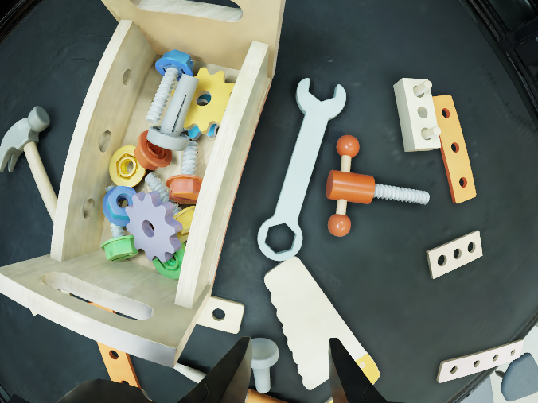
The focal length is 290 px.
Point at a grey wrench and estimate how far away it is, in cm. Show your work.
Location: (327, 110)
Opposite edges: (276, 260), (319, 101)
Size in the image = sqrt((319 - 276)^2 + (260 - 101)^2) = 165 px
True size: about 14.1 cm
Distance from the camera = focal length * true size / size in the image = 290 * 14.1 / 165 = 24.8 cm
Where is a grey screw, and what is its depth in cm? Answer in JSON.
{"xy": [178, 108], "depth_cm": 18.5}
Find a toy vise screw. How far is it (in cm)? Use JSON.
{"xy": [357, 187], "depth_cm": 23.2}
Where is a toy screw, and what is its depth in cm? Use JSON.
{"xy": [263, 346], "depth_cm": 24.2}
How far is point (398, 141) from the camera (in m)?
0.260
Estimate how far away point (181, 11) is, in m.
0.139
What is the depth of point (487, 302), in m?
0.297
